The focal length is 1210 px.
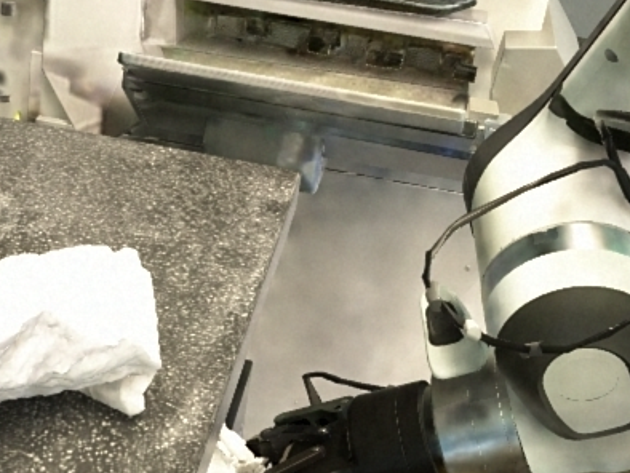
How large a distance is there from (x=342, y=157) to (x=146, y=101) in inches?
8.50

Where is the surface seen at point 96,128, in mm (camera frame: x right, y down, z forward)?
(-247, -122, 1368)

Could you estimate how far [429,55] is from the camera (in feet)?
4.348

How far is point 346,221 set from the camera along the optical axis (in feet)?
4.530

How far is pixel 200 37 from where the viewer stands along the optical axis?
4.477 ft

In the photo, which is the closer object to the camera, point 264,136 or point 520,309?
point 520,309

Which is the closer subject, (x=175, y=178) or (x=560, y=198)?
(x=560, y=198)

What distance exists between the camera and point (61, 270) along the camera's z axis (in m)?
0.642

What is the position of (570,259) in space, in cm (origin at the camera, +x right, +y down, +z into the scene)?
(13.1, 1.2, 62.7)

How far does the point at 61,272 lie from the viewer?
0.641 meters

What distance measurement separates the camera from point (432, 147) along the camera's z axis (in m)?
1.192

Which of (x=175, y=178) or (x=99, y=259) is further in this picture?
(x=175, y=178)

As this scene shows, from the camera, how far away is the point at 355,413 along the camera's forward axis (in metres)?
0.743

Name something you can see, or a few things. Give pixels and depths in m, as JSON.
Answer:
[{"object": "long crumpled paper", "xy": [27, 350], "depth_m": 0.588}]

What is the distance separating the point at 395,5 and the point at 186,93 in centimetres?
27.5

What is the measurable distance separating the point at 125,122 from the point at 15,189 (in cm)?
47.6

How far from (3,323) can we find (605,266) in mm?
303

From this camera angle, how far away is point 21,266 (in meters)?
0.658
